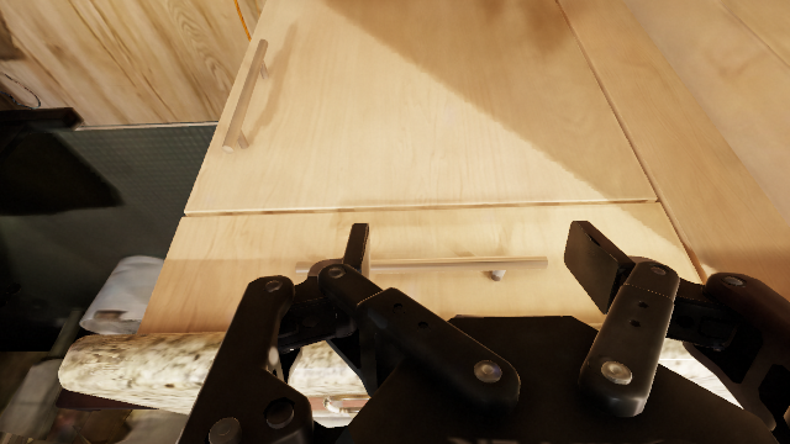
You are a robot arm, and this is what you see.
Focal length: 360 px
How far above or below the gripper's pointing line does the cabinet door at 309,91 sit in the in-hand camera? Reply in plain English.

Move 3.3 cm up.

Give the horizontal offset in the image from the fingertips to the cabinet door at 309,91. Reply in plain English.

It's 14.4 cm left.

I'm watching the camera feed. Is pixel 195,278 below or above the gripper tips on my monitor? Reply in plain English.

Pixel 195,278 appears below the gripper tips in the frame.

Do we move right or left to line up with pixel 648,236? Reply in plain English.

Right, no doubt.

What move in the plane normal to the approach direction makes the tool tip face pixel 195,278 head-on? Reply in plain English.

Move 20.9 cm left and 10.4 cm down.

